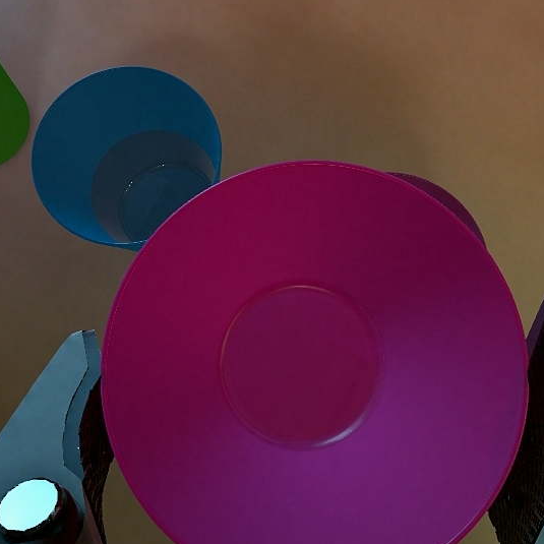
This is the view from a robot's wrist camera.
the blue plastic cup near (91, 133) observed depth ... 25.7 centimeters
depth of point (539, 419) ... 9.5 centimeters
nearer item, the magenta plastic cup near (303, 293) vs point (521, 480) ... Point (521, 480)
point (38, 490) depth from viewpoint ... 6.9 centimeters
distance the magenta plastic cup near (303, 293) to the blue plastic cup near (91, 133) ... 14.2 centimeters
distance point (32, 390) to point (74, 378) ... 0.7 centimeters
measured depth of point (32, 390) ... 9.5 centimeters
